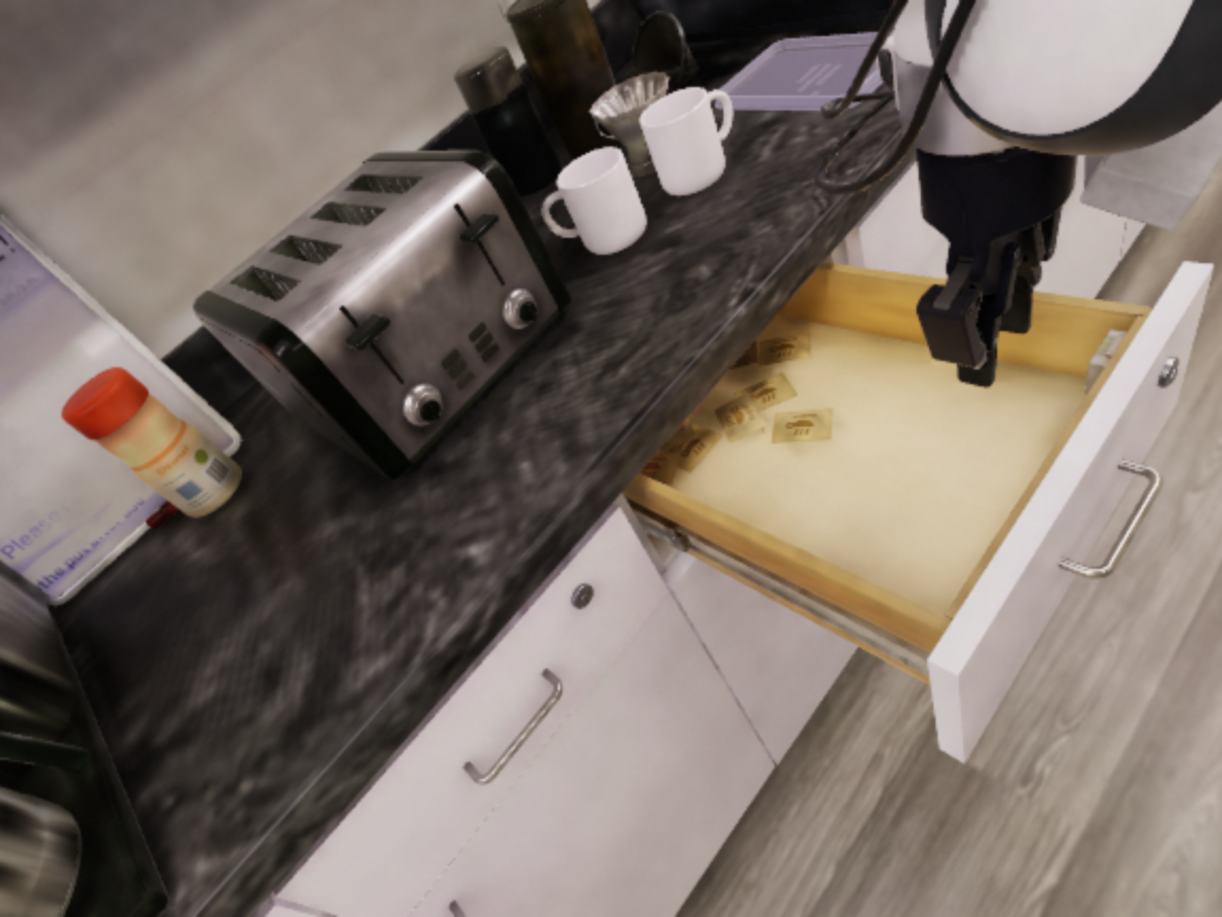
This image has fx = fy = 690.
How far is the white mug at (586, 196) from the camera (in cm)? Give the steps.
Actual size ≈ 11.2 cm
Endpoints: (573, 161), (609, 254)
Size in pixels = √((609 − 573)² + (254 − 161)²) = 100 px
Distance from the camera = focal length × actual size / size in pixels = 690 × 11.2 / 100 = 77.3 cm
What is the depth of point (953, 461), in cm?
62.0
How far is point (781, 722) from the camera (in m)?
1.04
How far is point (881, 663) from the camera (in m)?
1.23
